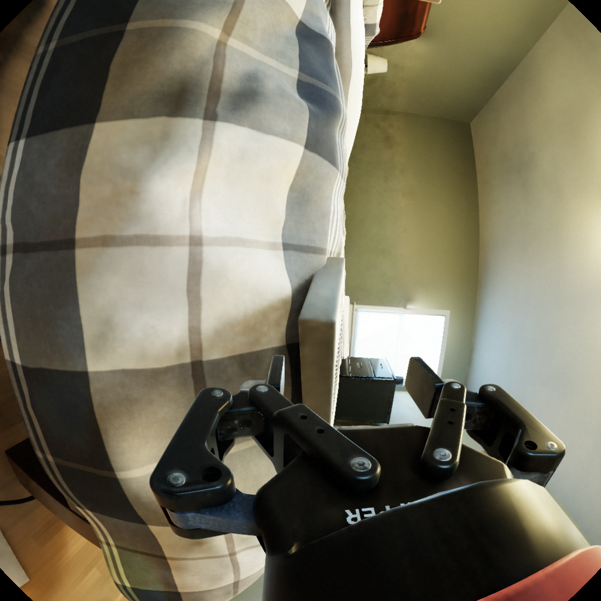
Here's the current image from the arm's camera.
| the small grey box at 324,395 side relative to gripper (left/right) | left |
| point 311,113 lateral side relative to the gripper | left |
| remaining stroke from the gripper tips to the small grey box at 324,395 | 19 millimeters |
| finger alignment to point 320,405 | 13 millimeters to the left / 47 millimeters down |
| point 336,108 ahead of fingertips along the gripper's pointing direction | 83 millimeters |
| gripper advance to level with point 320,405 | 24 millimeters |
| in-hand camera vertical offset from the tool axis to the small grey box at 324,395 | 34 millimeters down |
